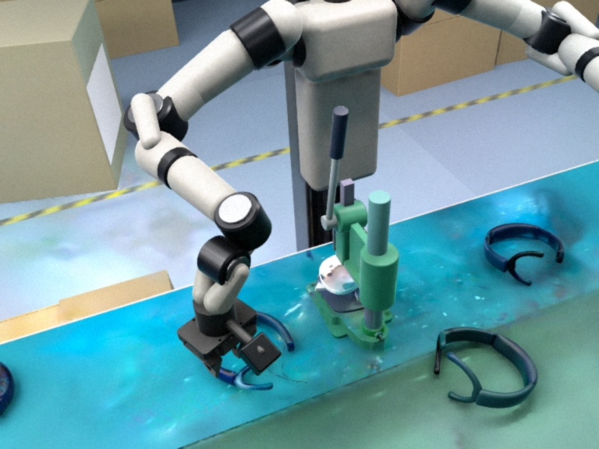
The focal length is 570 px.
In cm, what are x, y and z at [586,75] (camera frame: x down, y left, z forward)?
(-27.0, -52.0, 102.7)

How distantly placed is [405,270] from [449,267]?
0.09 metres

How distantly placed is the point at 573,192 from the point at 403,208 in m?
1.19

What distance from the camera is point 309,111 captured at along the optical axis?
1.17m

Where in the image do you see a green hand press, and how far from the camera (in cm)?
(355, 283), 103.8 cm

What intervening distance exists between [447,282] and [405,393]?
0.28m

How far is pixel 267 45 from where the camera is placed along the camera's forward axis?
0.93 m

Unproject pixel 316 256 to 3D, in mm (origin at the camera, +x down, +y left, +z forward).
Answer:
(69, -37, 1239)

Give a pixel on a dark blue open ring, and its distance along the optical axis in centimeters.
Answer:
[551, 238], 119.5 centimeters

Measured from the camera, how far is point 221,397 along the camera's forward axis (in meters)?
0.97

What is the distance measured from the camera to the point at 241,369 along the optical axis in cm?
101.8

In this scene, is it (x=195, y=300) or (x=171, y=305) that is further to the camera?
(x=171, y=305)

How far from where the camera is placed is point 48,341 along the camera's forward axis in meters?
1.09

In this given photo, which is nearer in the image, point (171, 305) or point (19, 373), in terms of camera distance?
point (19, 373)

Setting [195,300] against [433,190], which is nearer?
[195,300]

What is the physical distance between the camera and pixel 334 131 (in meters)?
0.81

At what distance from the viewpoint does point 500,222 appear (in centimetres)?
129.6

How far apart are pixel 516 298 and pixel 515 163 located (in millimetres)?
1829

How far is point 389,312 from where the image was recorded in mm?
1091
